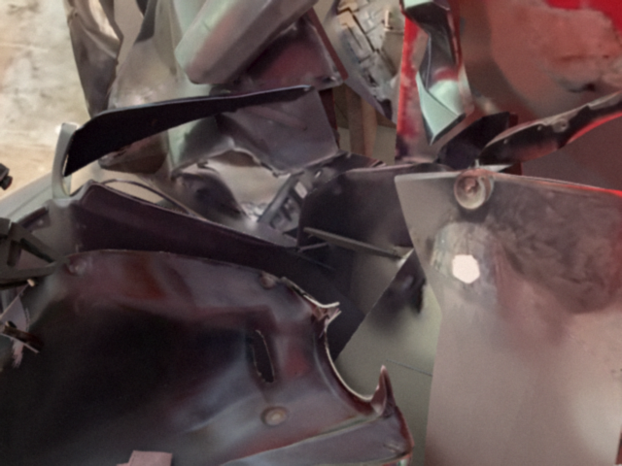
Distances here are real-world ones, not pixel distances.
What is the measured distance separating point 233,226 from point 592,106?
0.596 meters

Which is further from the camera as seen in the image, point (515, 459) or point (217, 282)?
point (217, 282)

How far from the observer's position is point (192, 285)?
105.55 inches

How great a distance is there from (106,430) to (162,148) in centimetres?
43.7

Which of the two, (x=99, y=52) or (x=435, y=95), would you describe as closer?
(x=435, y=95)

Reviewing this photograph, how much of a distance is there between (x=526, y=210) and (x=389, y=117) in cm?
65.8

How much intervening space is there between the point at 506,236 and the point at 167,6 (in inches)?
32.84

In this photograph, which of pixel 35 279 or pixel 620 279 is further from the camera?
pixel 35 279

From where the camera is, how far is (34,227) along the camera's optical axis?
108.90 inches

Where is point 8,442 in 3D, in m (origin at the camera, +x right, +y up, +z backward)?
(-0.343, -0.237, -2.643)

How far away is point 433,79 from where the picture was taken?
8.922 feet

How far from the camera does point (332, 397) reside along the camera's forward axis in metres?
2.710

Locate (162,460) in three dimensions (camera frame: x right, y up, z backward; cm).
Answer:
(-16.8, -25.8, -264.6)

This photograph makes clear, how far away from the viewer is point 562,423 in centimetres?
246.6

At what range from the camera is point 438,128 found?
270.9cm

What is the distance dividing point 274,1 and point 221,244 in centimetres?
32.3

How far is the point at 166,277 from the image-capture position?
2663mm

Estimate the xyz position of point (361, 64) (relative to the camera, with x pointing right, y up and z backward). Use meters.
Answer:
(0.065, 0.219, -3.026)

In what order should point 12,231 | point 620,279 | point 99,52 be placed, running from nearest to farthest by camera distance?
point 620,279, point 12,231, point 99,52

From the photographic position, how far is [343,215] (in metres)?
2.784

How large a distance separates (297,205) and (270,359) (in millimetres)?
275

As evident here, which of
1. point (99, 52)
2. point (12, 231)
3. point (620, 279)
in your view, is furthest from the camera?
point (99, 52)

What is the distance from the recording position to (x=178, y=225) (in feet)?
9.086
